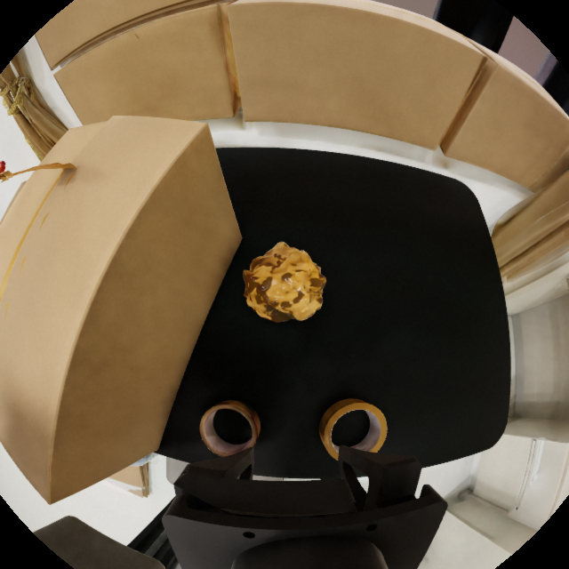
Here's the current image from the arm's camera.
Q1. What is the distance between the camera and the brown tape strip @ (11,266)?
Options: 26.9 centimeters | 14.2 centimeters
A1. 14.2 centimeters

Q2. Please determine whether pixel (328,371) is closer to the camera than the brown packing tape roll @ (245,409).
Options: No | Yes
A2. No

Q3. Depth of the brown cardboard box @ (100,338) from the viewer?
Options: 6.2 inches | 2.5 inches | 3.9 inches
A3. 6.2 inches

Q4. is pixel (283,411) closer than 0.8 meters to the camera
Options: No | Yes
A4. Yes

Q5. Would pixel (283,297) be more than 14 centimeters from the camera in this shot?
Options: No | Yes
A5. Yes

